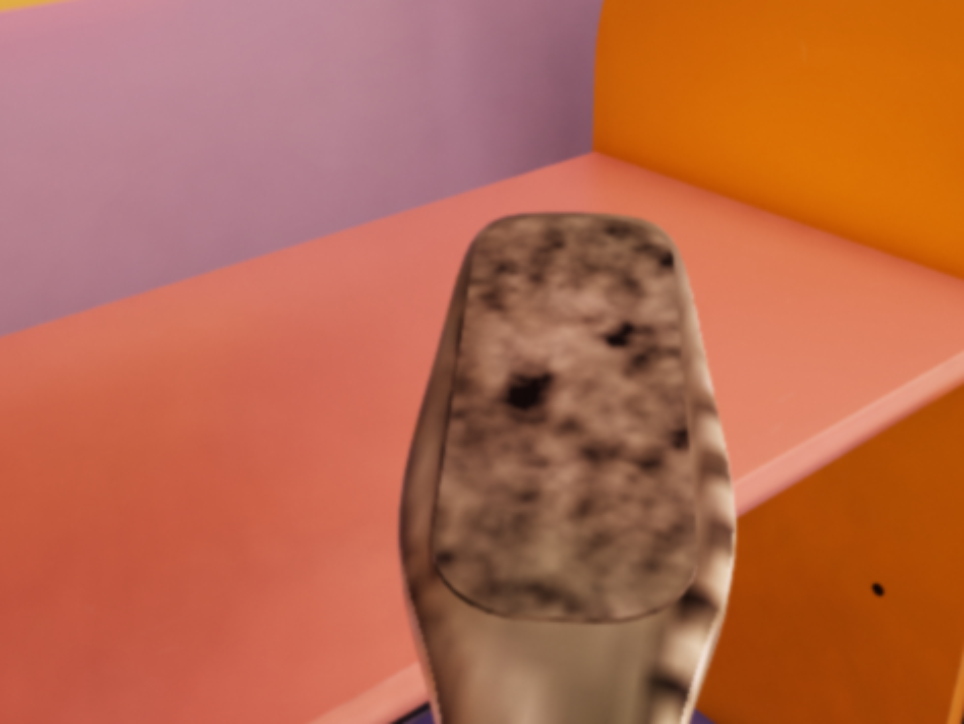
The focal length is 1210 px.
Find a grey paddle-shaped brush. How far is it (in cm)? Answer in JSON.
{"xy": [576, 720], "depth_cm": 11.8}
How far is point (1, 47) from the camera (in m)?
0.44
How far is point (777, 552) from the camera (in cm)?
49.8
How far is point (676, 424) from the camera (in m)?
0.15
